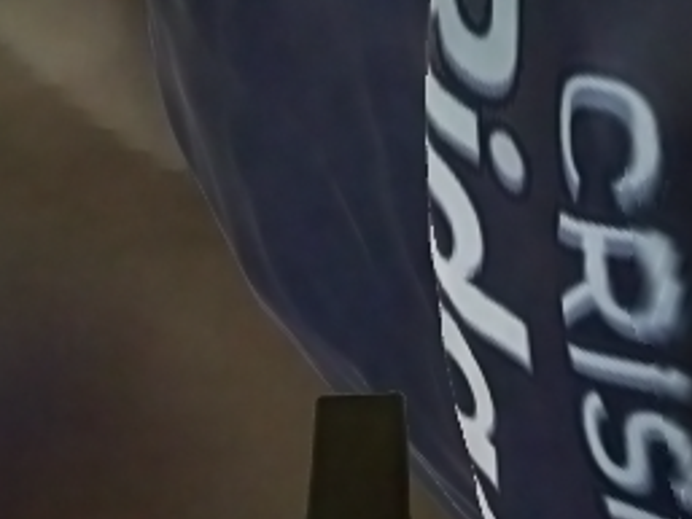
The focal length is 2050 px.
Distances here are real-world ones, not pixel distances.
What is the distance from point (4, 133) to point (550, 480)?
0.274 metres

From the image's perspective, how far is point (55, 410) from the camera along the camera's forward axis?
1.653ft

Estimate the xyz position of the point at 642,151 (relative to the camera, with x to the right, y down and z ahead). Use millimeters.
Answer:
(30, -11, 209)

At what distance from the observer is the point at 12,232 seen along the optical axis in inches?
19.87

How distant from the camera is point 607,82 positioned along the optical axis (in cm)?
20.9

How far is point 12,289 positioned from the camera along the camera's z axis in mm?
505

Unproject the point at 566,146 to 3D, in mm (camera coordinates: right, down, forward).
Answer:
(24, -12, 220)

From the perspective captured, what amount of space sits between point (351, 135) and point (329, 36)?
0.018 meters

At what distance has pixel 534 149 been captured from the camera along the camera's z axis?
0.228 meters

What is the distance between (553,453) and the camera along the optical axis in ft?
0.816

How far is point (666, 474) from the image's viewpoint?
0.762 ft

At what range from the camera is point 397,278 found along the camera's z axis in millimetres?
347
